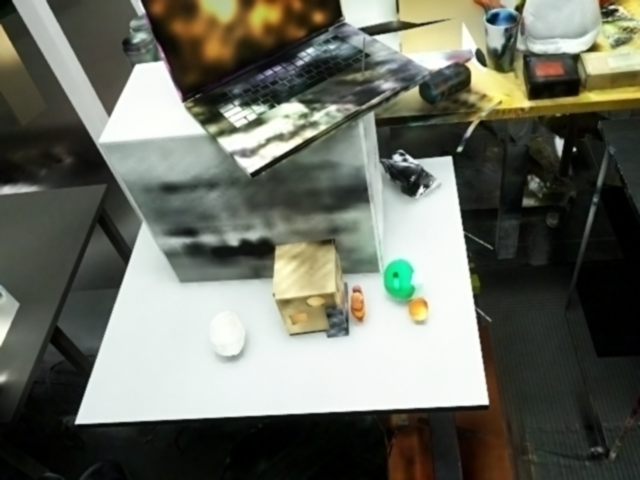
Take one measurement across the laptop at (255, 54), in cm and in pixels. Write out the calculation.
True span ≈ 36.3 cm
Edge pixels: (180, 98), (342, 5)
Apparent span = √((342 - 180)² + (98 - 5)²) = 187 px
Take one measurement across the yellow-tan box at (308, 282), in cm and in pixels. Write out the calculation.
True span ≈ 18.6 cm
Edge pixels: (303, 243), (315, 332)
Apparent span = √((315 - 303)² + (332 - 243)²) = 90 px
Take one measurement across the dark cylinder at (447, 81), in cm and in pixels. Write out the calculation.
True span ≈ 13.2 cm
Edge pixels: (420, 95), (470, 70)
Apparent span = √((470 - 420)² + (95 - 70)²) = 56 px
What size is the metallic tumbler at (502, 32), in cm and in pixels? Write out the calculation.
True span ≈ 14.7 cm
Edge pixels: (502, 9), (502, 71)
Apparent span = 71 - 9 = 62 px
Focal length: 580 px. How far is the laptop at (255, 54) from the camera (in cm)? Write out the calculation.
Depth = focal length × true span / apparent span = 580 × 36.3 / 187 = 112.6 cm
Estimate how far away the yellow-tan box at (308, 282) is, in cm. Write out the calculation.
Depth = focal length × true span / apparent span = 580 × 18.6 / 90 = 119.9 cm
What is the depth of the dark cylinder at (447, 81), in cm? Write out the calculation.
Depth = focal length × true span / apparent span = 580 × 13.2 / 56 = 136.7 cm
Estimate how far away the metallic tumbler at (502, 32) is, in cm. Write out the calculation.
Depth = focal length × true span / apparent span = 580 × 14.7 / 62 = 137.5 cm
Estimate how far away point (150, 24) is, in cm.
94.6
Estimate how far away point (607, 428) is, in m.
1.60
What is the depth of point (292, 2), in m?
1.06
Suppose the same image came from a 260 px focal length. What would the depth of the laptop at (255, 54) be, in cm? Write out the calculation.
Depth = focal length × true span / apparent span = 260 × 36.3 / 187 = 50.5 cm
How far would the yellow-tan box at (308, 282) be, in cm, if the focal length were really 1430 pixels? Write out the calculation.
Depth = focal length × true span / apparent span = 1430 × 18.6 / 90 = 295.5 cm
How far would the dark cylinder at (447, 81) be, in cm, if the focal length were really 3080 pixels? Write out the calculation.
Depth = focal length × true span / apparent span = 3080 × 13.2 / 56 = 726.0 cm
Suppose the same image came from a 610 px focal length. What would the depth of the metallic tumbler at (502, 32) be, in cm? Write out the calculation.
Depth = focal length × true span / apparent span = 610 × 14.7 / 62 = 144.6 cm
